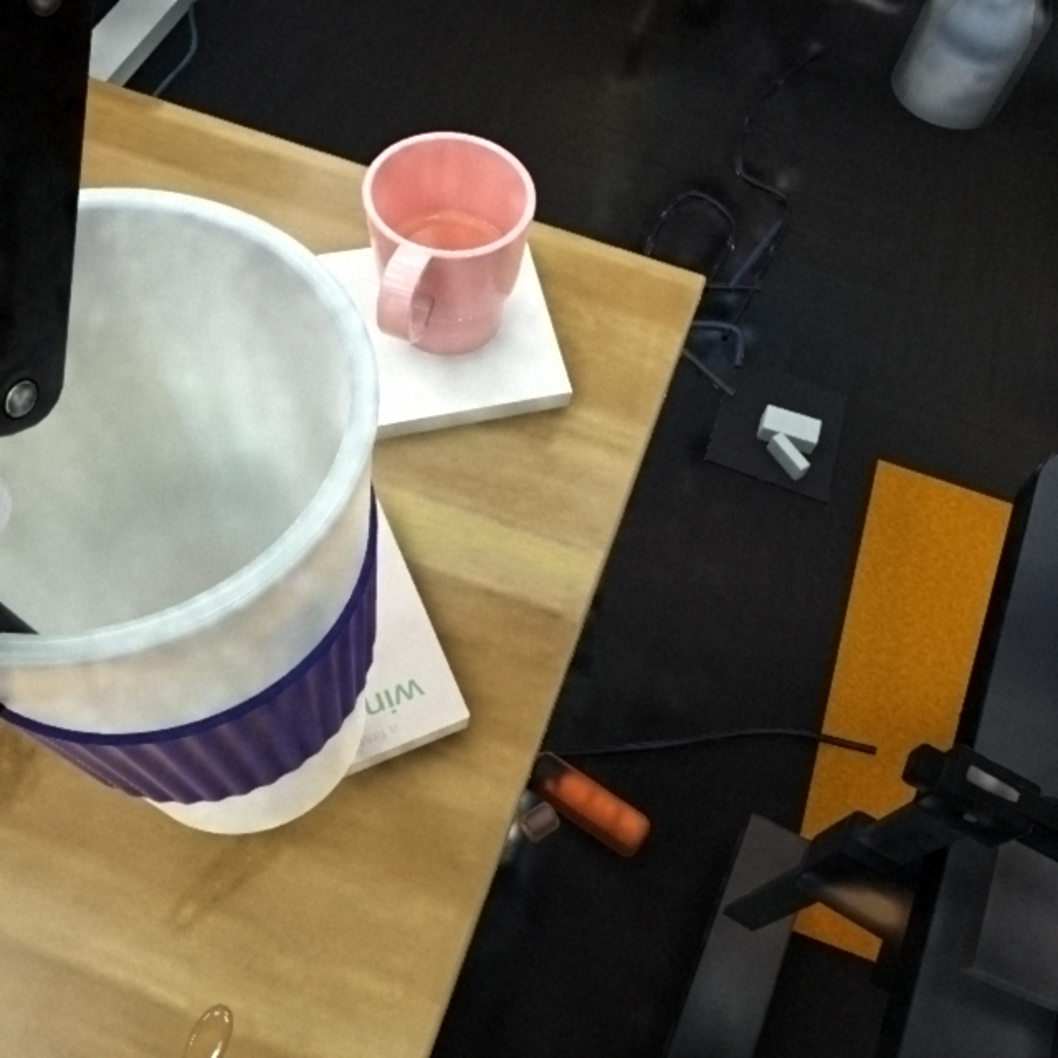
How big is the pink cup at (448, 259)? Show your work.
Physical size ≈ 8.3 cm
Opposite edges: (448, 132), (448, 355)
Size in pixels = 355 − 132 = 223 px
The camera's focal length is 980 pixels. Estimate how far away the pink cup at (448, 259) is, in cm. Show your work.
Depth = focal length × physical size ÷ size in pixels = 980 × 8.3 ÷ 223 = 36.5 cm
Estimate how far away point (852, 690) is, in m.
1.134
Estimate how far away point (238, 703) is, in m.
0.173
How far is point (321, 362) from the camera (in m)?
0.181
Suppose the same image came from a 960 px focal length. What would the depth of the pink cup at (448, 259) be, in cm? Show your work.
Depth = focal length × physical size ÷ size in pixels = 960 × 8.3 ÷ 223 = 35.7 cm
